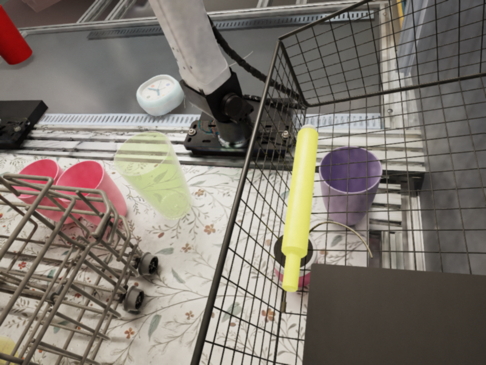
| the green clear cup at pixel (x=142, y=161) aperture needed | 8 cm. |
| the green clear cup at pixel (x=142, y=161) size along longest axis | 15 cm. |
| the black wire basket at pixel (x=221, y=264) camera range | 15 cm. |
